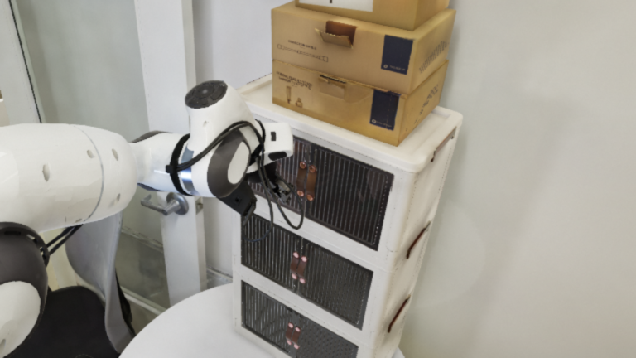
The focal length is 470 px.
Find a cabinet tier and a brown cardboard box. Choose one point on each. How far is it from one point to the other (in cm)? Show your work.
Cabinet tier: pixel (355, 312), depth ≈ 115.9 cm
Brown cardboard box: pixel (375, 111), depth ≈ 92.3 cm
Difference in the image plane ≈ 46.8 cm
Depth difference = 115.9 - 92.3 = 23.6 cm
Total distance = sqrt(difference in the image plane^2 + depth difference^2) = sqrt(46.8^2 + 23.6^2) = 52.4 cm
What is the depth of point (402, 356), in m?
1.49
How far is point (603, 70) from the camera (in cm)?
98.1
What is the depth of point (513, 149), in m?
1.15
